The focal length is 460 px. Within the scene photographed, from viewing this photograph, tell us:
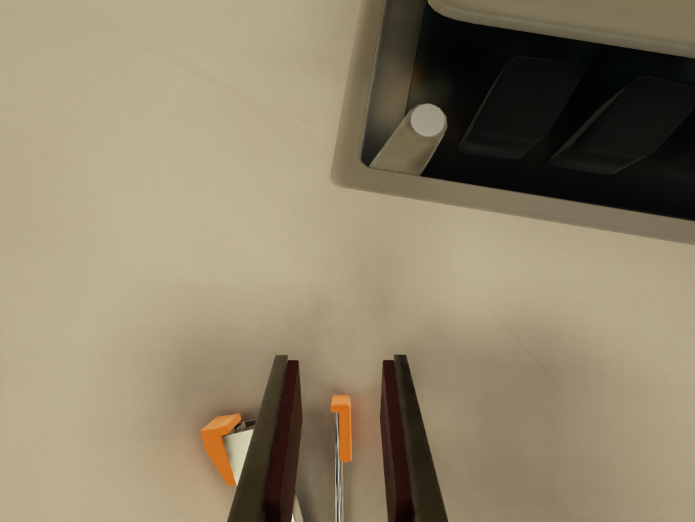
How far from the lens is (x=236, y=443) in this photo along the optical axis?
0.15 metres

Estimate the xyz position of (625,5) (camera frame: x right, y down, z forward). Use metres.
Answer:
(0.081, -0.075, 0.136)

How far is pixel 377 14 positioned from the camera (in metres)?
0.18

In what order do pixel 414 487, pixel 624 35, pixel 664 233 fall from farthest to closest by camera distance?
pixel 664 233
pixel 624 35
pixel 414 487

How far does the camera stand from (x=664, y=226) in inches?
6.95

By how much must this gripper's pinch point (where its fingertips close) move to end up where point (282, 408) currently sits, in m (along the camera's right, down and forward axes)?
(-0.014, -0.002, -0.021)

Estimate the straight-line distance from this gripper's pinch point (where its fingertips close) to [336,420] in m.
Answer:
0.03

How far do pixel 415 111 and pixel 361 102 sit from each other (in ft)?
0.08

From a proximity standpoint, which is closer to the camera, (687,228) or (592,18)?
(592,18)

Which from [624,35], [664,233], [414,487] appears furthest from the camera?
[664,233]

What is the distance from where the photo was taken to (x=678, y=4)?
0.14 metres

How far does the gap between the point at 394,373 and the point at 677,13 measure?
0.13 m

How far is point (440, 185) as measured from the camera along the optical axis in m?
0.18

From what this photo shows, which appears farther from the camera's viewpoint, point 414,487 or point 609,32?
point 609,32

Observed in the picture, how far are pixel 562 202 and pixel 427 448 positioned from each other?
4.68 inches

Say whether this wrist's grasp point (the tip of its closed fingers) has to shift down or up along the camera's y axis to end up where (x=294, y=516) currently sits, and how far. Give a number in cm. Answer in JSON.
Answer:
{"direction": "down", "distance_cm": 4.7}

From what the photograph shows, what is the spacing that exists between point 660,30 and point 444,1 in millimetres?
60

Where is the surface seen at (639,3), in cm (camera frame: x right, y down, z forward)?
(8.7, -7.6, 13.8)

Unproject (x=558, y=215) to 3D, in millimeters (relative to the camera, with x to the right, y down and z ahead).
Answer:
(81, -17, 177)

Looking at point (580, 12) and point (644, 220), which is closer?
point (580, 12)

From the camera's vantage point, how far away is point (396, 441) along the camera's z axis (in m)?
0.10

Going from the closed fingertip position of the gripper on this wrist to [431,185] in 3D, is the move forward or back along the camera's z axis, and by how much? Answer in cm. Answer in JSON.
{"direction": "forward", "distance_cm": 4.5}

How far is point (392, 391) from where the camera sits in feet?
0.38

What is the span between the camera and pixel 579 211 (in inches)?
6.97

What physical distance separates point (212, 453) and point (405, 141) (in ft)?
0.44

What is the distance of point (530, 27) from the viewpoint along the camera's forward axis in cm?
12.5

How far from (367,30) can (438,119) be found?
1.78 inches
